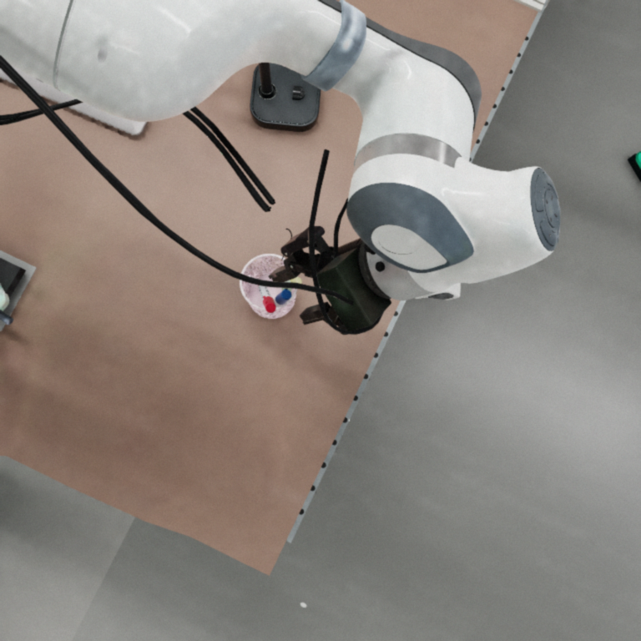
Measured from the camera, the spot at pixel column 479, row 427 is 5.1 ft away.
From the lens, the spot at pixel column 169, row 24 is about 1.0 ft away.
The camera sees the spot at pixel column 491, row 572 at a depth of 4.9 ft.
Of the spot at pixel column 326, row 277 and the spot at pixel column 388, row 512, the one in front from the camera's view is the spot at pixel column 326, row 277.
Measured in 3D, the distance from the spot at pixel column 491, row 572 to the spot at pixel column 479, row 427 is 1.4 ft.
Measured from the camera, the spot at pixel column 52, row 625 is 4.7 ft away.
